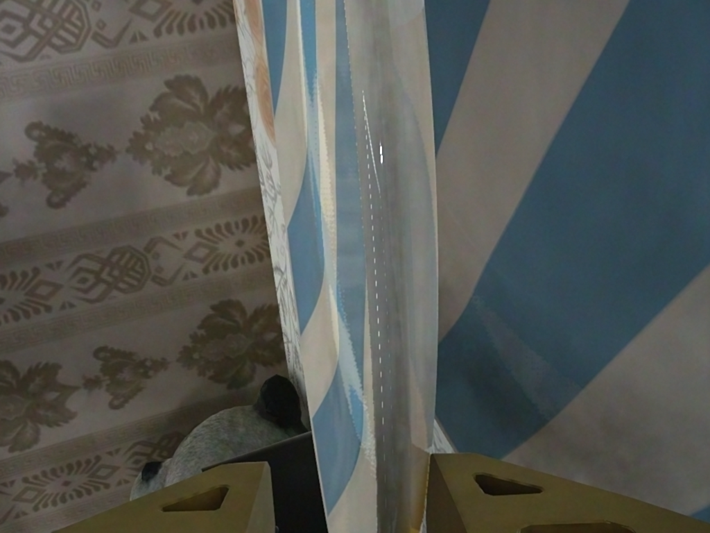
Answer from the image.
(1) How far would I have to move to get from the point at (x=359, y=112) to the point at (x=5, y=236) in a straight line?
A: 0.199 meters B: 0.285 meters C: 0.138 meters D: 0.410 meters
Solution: D
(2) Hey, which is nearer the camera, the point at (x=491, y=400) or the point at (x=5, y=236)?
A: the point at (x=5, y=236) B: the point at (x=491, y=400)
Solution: B
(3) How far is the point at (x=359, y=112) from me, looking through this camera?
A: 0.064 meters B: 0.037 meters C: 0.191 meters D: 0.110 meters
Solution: A
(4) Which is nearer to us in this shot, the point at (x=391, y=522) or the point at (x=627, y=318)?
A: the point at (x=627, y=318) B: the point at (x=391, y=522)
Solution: B
